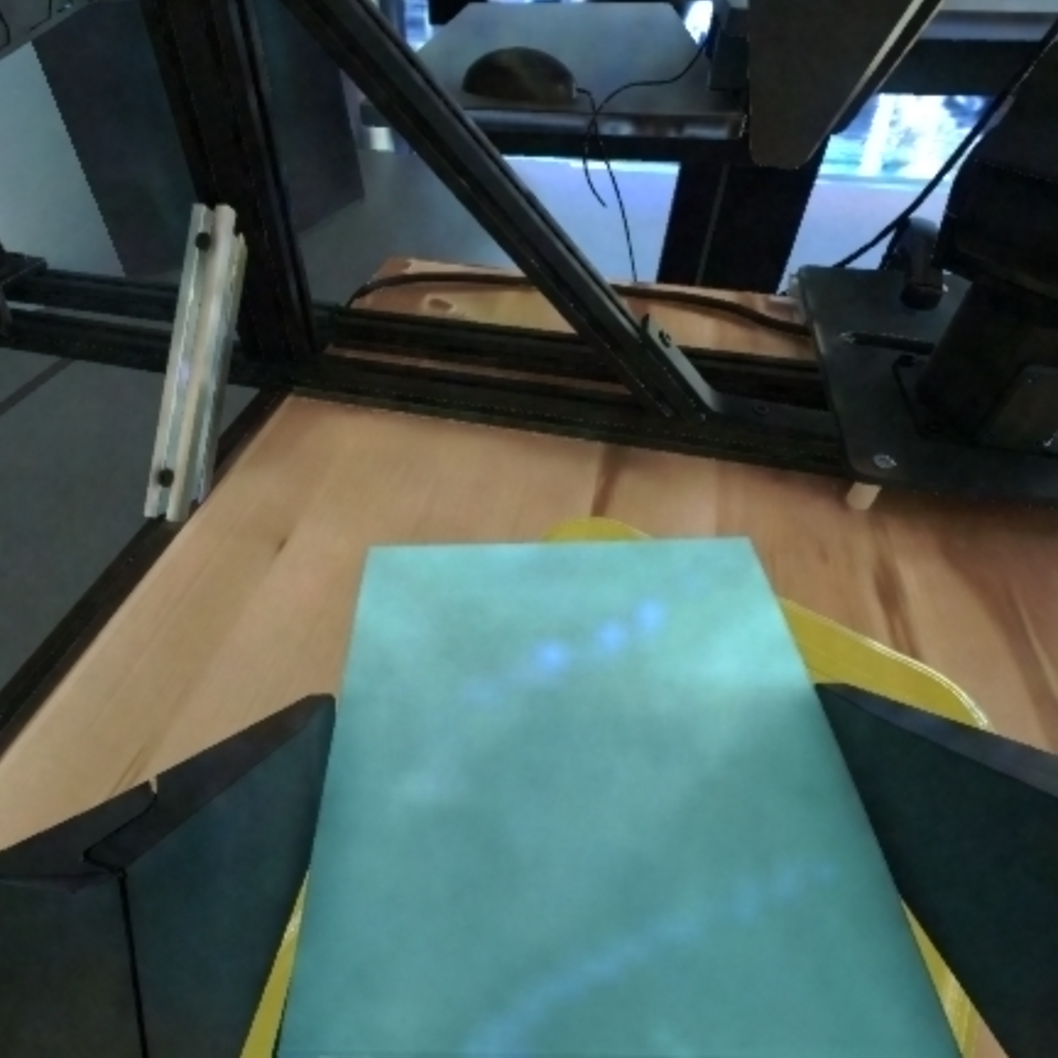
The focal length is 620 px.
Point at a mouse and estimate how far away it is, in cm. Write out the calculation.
Position in the image: (495, 67)
Edges: (463, 73), (572, 73)
Size in pixels = 572 - 463 = 109 px
Real size: about 10.5 cm
Distance from the camera = focal length * real size / size in pixels = 620 * 10.5 / 109 = 59.7 cm
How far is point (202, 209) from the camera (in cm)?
29.8
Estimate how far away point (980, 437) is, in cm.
27.7
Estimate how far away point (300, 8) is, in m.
0.23
